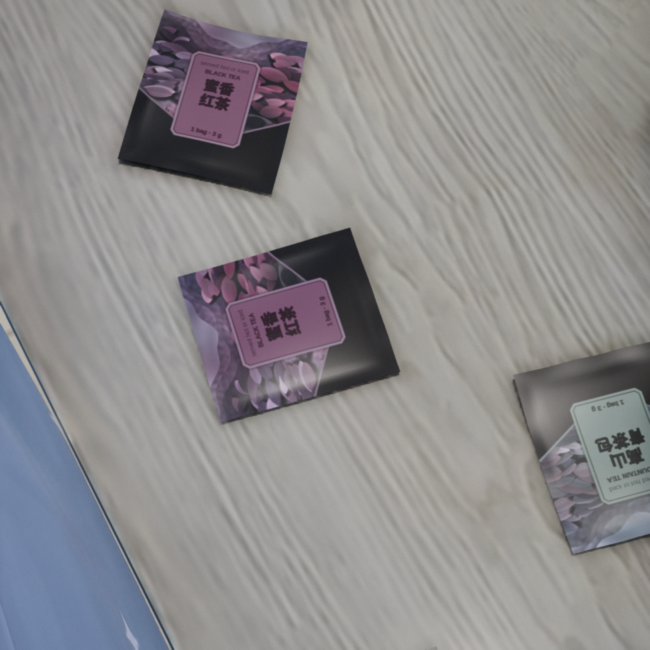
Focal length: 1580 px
Tell me the distance between the spot at (180, 591) and the pink label black packet at (279, 338). In cm, please.
12.9 cm
In this picture, how far from the camera is the pink label black packet at (279, 338) (cm)?
75.8 cm
What is the distance between the camera and the spot at (180, 591) (cm)?
71.6 cm
